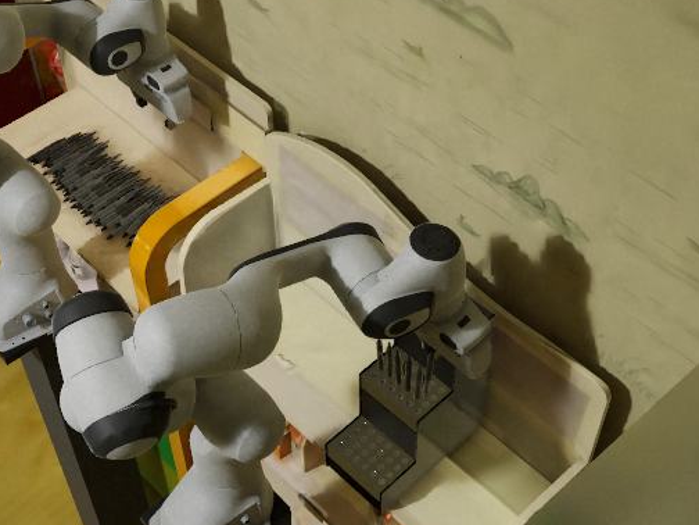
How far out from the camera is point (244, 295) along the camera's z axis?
1.394 metres

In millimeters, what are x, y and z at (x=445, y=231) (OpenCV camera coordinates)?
(132, -43, 1530)

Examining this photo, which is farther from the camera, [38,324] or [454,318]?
[38,324]

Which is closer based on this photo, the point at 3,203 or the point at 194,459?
the point at 194,459

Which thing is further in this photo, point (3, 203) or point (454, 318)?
point (3, 203)

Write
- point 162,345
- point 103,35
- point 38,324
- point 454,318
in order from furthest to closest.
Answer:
point 38,324, point 103,35, point 454,318, point 162,345

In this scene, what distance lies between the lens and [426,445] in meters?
1.935

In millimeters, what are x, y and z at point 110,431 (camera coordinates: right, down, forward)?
(-287, 202, 1330)

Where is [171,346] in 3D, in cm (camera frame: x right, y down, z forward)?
(-21.2, 10.0, 132.3)

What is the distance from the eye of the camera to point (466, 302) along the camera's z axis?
162.4 centimetres

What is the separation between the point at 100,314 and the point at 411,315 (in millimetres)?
419

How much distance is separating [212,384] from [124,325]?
296 millimetres

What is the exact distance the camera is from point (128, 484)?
9.082 feet

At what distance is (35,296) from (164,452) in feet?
2.461

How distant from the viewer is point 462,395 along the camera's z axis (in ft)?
6.322

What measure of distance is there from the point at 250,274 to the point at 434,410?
0.555 metres

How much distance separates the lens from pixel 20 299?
7.010 ft

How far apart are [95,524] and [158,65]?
4.395 feet

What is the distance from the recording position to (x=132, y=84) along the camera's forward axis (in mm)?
2141

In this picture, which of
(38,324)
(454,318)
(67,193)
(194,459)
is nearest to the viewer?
(454,318)

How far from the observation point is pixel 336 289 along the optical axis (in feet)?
5.126

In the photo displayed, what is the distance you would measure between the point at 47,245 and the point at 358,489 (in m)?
0.740

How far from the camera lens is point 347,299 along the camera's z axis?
1.541m
